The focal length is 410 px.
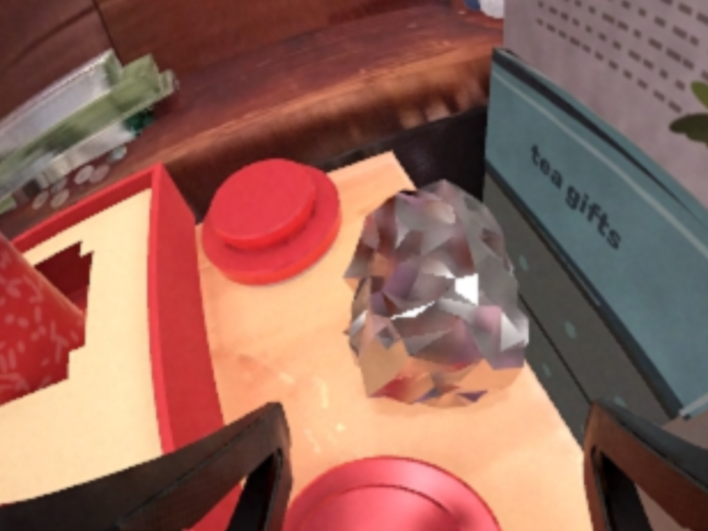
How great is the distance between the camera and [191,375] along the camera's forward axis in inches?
7.37

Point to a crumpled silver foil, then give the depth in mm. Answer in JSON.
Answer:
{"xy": [405, 290], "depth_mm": 156}

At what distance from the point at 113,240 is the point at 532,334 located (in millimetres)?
436

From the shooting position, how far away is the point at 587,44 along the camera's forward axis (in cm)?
20.7

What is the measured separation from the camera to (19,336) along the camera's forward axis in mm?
175

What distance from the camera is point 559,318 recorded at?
369mm

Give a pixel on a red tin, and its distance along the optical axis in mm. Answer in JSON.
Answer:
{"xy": [24, 339], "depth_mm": 178}

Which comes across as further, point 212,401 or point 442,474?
point 212,401

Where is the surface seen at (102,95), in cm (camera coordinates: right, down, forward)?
(-26.7, -16.4, 34.6)

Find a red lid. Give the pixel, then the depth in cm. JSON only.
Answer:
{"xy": [244, 224], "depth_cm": 23.3}

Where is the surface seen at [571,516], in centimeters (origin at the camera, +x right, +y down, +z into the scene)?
(9.0, 11.4, 14.1)

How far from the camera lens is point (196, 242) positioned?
279mm

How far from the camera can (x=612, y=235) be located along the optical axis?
0.814 ft

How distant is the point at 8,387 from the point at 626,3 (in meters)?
0.41

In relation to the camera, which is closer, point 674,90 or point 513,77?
point 674,90

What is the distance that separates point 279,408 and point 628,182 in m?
0.24

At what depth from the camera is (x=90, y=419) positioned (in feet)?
0.54

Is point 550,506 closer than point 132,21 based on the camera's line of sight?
Yes

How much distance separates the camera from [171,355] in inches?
6.87

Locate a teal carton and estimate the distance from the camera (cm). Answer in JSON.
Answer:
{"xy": [640, 251], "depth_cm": 22.5}

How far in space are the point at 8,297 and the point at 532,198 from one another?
15.59 inches
